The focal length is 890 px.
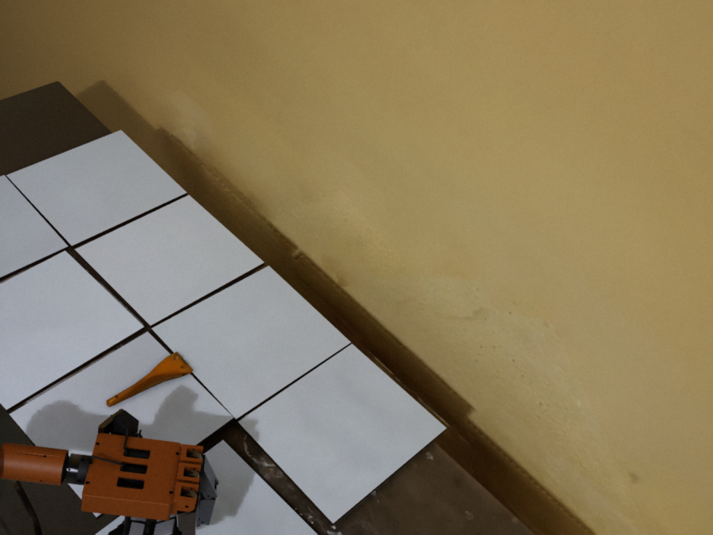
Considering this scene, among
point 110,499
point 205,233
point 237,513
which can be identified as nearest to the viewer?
point 110,499

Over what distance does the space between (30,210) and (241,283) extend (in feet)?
1.549

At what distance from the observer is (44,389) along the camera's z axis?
1587 mm

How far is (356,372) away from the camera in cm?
171.9

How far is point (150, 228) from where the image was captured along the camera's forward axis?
1.881 meters

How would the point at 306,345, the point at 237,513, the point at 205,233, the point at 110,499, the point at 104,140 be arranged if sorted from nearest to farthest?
1. the point at 110,499
2. the point at 237,513
3. the point at 306,345
4. the point at 205,233
5. the point at 104,140

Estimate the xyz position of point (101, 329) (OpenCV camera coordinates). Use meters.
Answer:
(-0.484, 0.117, 1.687)

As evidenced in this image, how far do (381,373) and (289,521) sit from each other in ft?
1.183

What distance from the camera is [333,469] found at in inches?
61.69

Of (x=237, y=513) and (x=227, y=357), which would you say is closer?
(x=237, y=513)

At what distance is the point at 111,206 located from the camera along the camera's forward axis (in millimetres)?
1903

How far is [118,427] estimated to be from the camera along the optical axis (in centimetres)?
133.3

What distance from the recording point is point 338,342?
1.761 meters

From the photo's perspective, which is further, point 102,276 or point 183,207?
point 183,207

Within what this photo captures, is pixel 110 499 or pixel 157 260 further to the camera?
pixel 157 260

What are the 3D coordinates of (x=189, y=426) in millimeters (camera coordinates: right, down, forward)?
(-296, 282, 1579)

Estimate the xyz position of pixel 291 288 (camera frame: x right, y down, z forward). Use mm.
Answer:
(-134, 42, 1835)

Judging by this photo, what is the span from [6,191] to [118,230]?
0.841ft

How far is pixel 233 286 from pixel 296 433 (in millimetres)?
362

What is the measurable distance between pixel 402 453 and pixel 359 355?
22.5cm

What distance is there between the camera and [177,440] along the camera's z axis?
155.7cm

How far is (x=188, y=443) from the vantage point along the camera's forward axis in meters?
1.557

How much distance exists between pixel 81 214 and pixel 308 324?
1.776 feet
